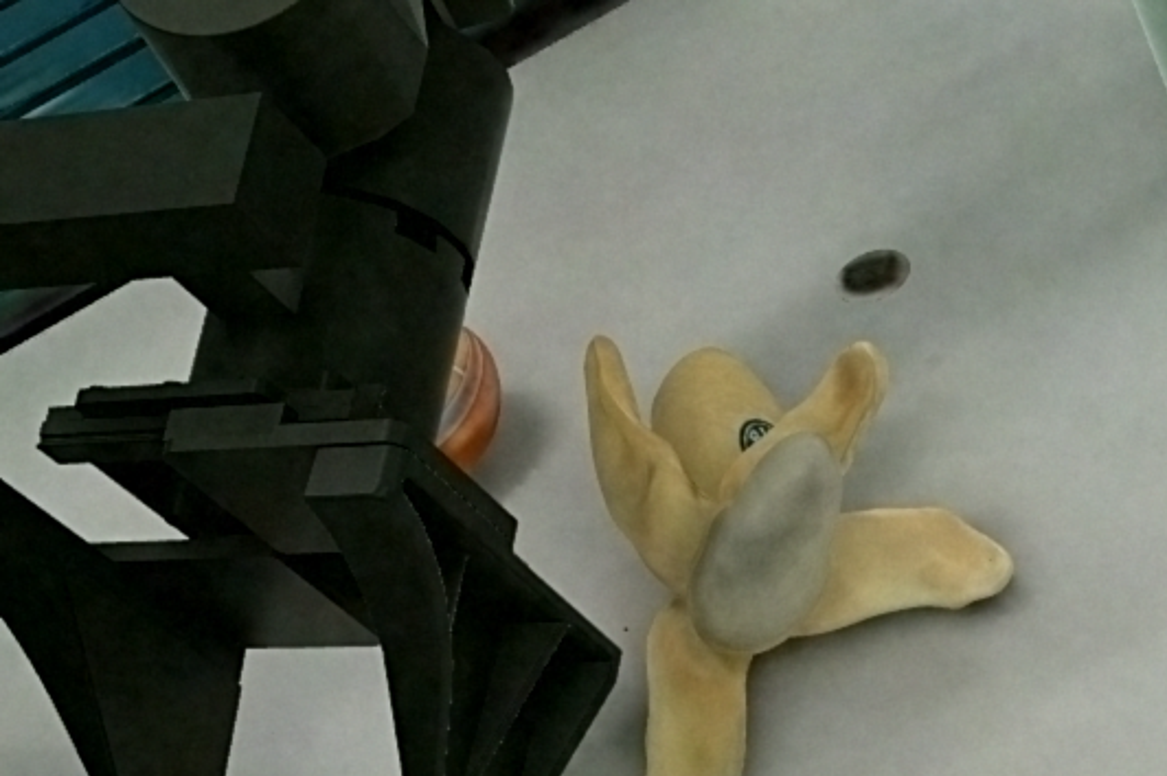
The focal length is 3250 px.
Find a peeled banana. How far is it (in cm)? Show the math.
Location: (775, 540)
Endpoints: (669, 588), (1000, 545)
Span in the image = √((1000 - 669)² + (588 - 545)²) = 334 px
Real span ≈ 8.0 cm
Distance = focal length × real span / span in the image = 3250 × 8.0 / 334 = 77.8 cm
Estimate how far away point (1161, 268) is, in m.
0.858
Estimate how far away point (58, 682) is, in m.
0.725
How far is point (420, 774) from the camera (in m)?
0.690
